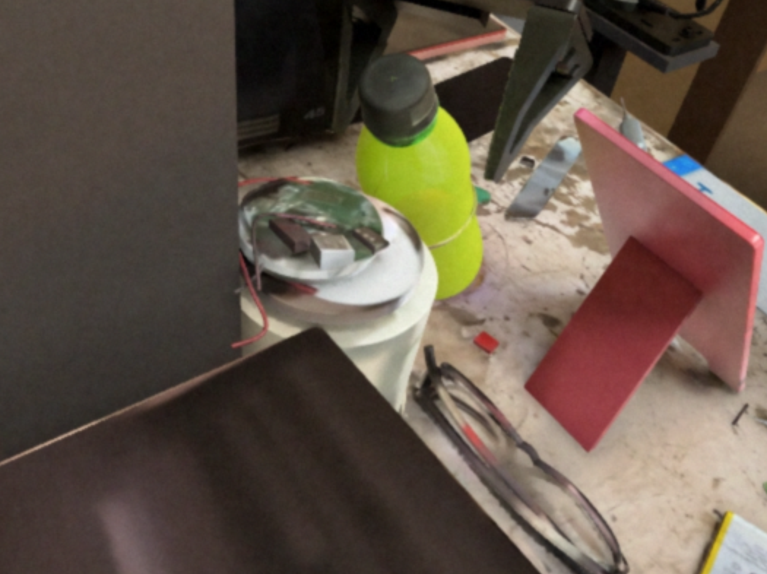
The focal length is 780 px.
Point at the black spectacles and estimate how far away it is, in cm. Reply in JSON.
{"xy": [593, 568], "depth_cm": 34.6}
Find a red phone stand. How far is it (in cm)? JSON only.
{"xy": [694, 281], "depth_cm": 35.2}
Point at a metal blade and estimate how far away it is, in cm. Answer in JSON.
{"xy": [558, 164], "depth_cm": 58.7}
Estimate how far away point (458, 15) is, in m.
0.389
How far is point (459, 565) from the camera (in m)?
0.225
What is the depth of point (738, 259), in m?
0.290
